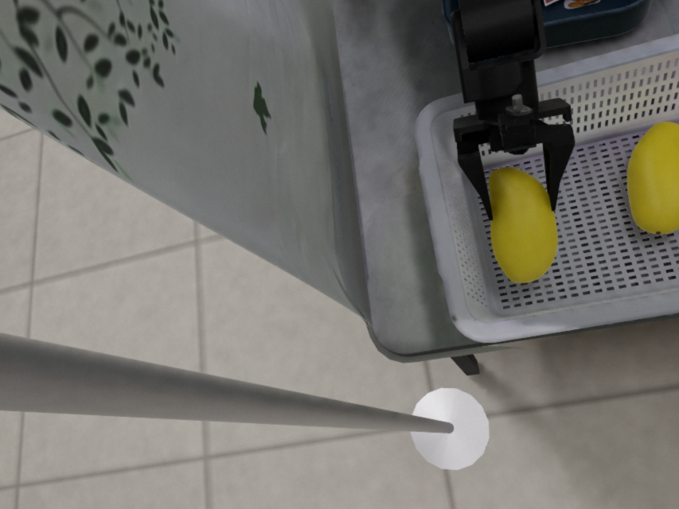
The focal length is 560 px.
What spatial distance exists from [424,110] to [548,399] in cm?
89.5

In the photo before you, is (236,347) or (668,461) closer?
(668,461)

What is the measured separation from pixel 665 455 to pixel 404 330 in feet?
2.794

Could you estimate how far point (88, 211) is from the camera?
182.5 cm

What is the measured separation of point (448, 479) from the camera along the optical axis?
127.8 centimetres

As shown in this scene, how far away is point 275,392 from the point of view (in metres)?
0.365

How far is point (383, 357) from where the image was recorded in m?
1.402

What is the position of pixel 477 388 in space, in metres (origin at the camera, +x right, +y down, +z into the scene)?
(0.319, 0.310, 1.316)

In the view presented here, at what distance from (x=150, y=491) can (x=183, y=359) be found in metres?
0.344

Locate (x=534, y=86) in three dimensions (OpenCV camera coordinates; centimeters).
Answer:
(17.5, -15.1, 50.4)

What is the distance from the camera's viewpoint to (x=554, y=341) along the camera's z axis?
1.297 meters

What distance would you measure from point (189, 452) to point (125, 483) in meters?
0.201

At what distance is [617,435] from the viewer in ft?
3.959

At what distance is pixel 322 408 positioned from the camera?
44.1 cm

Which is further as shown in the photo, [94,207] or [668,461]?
[94,207]

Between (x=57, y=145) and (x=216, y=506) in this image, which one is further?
(x=57, y=145)

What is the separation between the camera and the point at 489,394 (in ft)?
4.279
